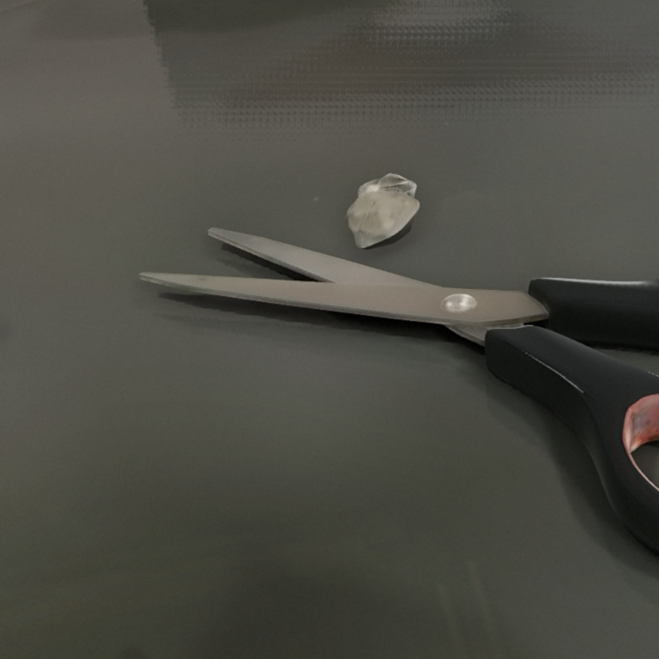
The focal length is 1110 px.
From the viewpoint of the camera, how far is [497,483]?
9.06 inches

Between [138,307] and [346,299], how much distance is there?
0.206 ft

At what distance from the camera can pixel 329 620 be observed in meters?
0.202

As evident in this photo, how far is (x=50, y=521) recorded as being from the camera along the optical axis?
234 millimetres

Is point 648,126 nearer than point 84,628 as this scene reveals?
No

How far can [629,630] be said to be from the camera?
193 mm

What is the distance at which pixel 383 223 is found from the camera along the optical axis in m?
0.322

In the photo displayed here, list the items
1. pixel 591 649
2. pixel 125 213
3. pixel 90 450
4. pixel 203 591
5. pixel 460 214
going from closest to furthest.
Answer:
pixel 591 649
pixel 203 591
pixel 90 450
pixel 460 214
pixel 125 213

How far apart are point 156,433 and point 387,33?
30.7 cm

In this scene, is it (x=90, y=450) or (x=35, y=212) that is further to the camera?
(x=35, y=212)

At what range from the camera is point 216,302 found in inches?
12.14

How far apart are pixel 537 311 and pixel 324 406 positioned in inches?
2.27

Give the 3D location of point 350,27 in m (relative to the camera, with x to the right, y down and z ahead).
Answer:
(0.010, -0.143, 0.523)

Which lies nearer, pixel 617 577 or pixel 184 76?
pixel 617 577

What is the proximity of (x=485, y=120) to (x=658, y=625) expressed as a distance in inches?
9.73

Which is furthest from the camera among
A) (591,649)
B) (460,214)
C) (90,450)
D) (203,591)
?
(460,214)

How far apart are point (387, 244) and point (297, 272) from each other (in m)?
0.028

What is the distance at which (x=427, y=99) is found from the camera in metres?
0.429

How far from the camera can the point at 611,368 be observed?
0.785 ft

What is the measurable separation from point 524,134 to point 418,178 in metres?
0.049

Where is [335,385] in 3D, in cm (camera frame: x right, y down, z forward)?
(0.2, 1.4, 26.7)

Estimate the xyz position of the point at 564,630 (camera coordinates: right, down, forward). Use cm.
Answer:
(4.1, 5.3, 19.4)

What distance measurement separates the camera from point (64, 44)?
54.9 cm
